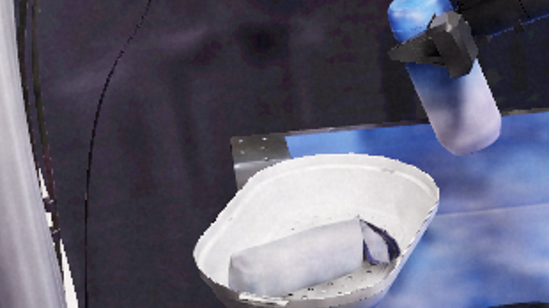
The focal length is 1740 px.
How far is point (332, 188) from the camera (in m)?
1.993
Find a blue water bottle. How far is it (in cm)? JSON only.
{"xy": [461, 98], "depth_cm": 188.2}
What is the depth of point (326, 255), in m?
1.809
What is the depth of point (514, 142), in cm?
211.1
